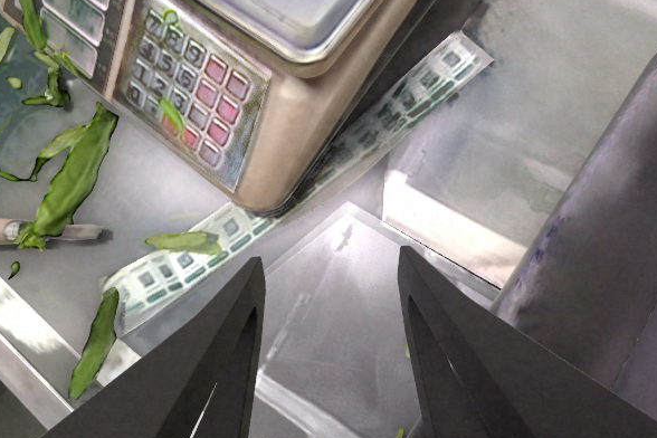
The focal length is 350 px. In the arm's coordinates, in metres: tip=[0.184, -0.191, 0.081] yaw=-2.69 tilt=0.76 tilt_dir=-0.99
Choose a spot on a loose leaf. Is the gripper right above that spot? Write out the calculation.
Loose leaf: at (43, 98)
Going straight down, the gripper lands at: (356, 257)
Error right in the picture ≈ -0.277 m
Error up in the picture ≈ 0.150 m
Picture right, in the arm's axes = (cos(yaw), sin(yaw)) = (cos(-2.69), sin(-2.69)) = (-0.900, -0.436)
Picture up, in the arm's axes = (-sin(yaw), cos(yaw)) = (0.436, -0.900)
Move = error right × picture right + error up × picture up = -0.277 × (-0.900, -0.436) + 0.150 × (0.436, -0.900) = (0.315, -0.014) m
New position = tip + move = (0.184, -0.191) + (0.315, -0.014) = (0.499, -0.205) m
Distance to move = √(0.315² + (-0.014)²) = 0.315 m
Lined up (within 0.02 m)? 0.315 ≥ 0.02, so no
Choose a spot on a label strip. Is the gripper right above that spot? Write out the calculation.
Label strip: at (324, 179)
Going straight down, the gripper lands at: (356, 257)
Error right in the picture ≈ -0.024 m
Error up in the picture ≈ 0.063 m
Picture right, in the arm's axes = (cos(yaw), sin(yaw)) = (cos(-2.69), sin(-2.69)) = (-0.900, -0.436)
Picture up, in the arm's axes = (-sin(yaw), cos(yaw)) = (0.436, -0.900)
Move = error right × picture right + error up × picture up = -0.024 × (-0.900, -0.436) + 0.063 × (0.436, -0.900) = (0.049, -0.046) m
New position = tip + move = (0.184, -0.191) + (0.049, -0.046) = (0.233, -0.237) m
Distance to move = √(0.049² + (-0.046)²) = 0.067 m
Lined up (within 0.02 m)? 0.067 ≥ 0.02, so no
